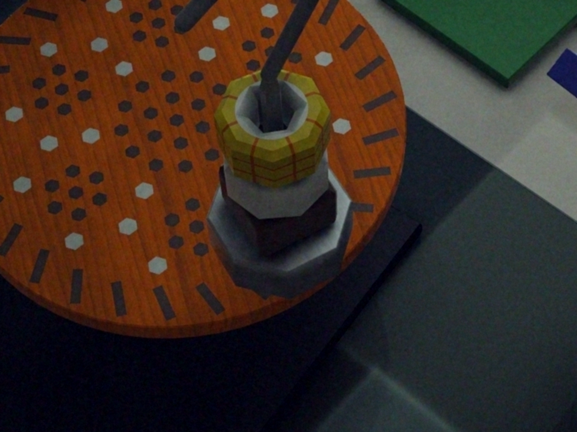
Seen from the camera, of point <74, 161> and point <264, 100> the further one is point <74, 161>.
Seen from the camera, of point <449, 122> and point <150, 184> the further one is point <449, 122>.
Seen from the camera, of point <446, 259> and point <85, 163> the further one is point <446, 259>.
